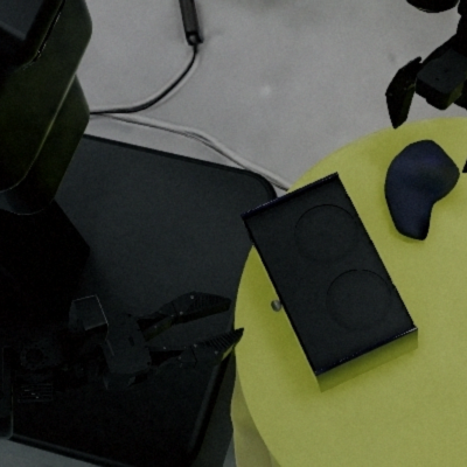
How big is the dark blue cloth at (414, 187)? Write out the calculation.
Real size ≈ 12.3 cm
Edge pixels: (394, 225), (438, 145)
Size in pixels = √((438 - 394)² + (225 - 145)²) = 91 px
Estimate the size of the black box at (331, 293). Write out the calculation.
Real size ≈ 25.9 cm
Edge pixels: (282, 196), (371, 369)
Size in pixels = √((371 - 282)² + (369 - 196)²) = 195 px
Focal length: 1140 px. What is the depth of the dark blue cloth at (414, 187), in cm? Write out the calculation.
Depth = focal length × real size / size in pixels = 1140 × 12.3 / 91 = 154.1 cm
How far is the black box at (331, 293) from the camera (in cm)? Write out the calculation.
Depth = focal length × real size / size in pixels = 1140 × 25.9 / 195 = 151.4 cm
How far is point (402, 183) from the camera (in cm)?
155.3
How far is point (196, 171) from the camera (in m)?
2.063
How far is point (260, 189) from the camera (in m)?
2.038
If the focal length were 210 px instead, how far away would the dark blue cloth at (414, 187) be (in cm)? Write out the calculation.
Depth = focal length × real size / size in pixels = 210 × 12.3 / 91 = 28.4 cm
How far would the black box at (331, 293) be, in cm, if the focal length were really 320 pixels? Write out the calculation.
Depth = focal length × real size / size in pixels = 320 × 25.9 / 195 = 42.5 cm
